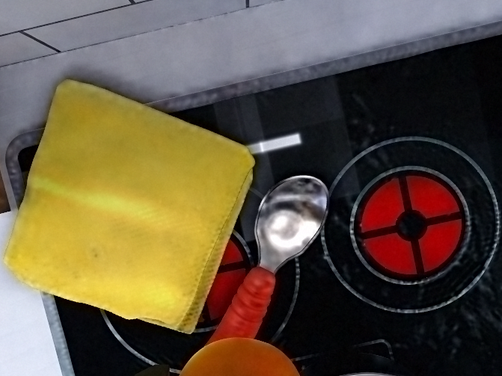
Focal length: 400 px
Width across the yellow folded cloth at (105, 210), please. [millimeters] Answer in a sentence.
Side to side, the width of the yellow folded cloth at (105, 210) is about 105 millimetres.

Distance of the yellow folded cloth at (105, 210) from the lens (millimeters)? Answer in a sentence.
Along the camera's viewing axis, the yellow folded cloth at (105, 210) is 196 millimetres out.

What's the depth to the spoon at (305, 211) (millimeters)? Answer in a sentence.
Measured from the camera, the spoon at (305, 211) is 200 millimetres away.

